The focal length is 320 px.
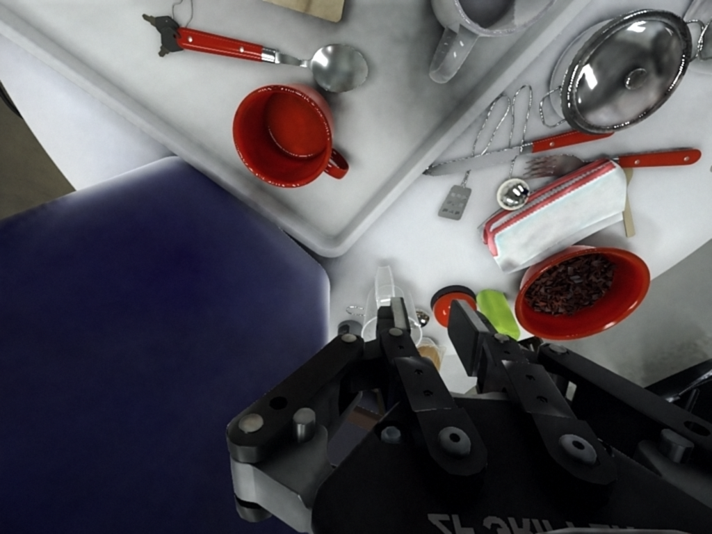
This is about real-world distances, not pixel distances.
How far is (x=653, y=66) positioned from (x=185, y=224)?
44.4cm

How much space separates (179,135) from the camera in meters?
0.36

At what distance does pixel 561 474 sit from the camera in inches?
2.50

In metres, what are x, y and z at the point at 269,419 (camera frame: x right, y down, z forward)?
(-0.022, 0.039, 0.081)

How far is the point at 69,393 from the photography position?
0.17 meters

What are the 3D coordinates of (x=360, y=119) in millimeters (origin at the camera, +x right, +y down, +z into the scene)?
(5, -164, 351)

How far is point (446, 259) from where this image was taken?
46.0cm

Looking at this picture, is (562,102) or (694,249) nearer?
(562,102)

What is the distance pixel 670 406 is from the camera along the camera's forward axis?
0.09 meters

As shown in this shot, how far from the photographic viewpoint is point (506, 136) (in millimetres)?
359

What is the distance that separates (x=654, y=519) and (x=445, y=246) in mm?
400

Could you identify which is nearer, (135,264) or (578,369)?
(578,369)

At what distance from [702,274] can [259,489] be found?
1397mm

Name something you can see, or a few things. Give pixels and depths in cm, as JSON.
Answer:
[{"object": "folded towel", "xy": [514, 247], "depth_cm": 40.7}, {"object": "red bowl", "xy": [601, 288], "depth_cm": 43.6}, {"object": "metal turner", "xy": [454, 188], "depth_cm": 39.5}, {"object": "spoon", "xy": [341, 61], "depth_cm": 31.3}, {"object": "red mug", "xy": [298, 132], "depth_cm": 36.0}]

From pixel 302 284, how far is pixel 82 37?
338 mm

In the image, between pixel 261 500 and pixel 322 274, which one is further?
pixel 322 274

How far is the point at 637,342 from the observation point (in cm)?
102.3

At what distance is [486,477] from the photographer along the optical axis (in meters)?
0.07
